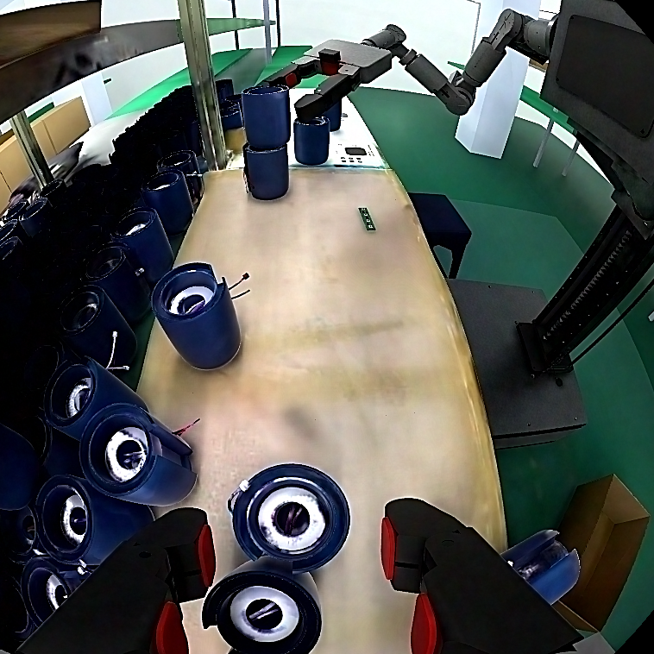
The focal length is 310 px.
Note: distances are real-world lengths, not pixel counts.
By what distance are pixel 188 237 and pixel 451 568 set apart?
603 mm

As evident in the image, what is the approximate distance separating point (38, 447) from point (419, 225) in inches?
28.41

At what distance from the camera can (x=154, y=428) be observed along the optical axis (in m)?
0.24

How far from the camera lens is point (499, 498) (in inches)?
12.16

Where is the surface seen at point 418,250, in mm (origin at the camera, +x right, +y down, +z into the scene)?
(168, -137, 543)

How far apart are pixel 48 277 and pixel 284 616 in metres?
0.55

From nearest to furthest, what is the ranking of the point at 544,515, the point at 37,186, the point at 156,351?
1. the point at 156,351
2. the point at 37,186
3. the point at 544,515

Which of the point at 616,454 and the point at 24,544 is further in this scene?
the point at 616,454

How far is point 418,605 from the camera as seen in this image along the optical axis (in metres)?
0.08

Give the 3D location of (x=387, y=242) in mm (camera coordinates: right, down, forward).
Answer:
(112, -151, 549)

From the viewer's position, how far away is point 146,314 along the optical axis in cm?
45.7

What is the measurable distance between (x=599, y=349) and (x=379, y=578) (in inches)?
73.87

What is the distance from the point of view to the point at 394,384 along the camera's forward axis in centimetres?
39.3

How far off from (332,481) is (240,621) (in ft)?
0.47

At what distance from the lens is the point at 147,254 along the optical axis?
438 millimetres

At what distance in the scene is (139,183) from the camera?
49.9 cm

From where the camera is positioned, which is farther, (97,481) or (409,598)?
(409,598)

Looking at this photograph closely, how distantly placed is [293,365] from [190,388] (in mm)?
138

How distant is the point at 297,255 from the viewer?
0.52 meters

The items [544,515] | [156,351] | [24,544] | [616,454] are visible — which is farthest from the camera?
[616,454]

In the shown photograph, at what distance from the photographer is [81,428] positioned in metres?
0.23

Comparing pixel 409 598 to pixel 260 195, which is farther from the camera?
pixel 260 195

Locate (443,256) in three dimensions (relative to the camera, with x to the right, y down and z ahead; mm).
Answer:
(647, -385, 1634)
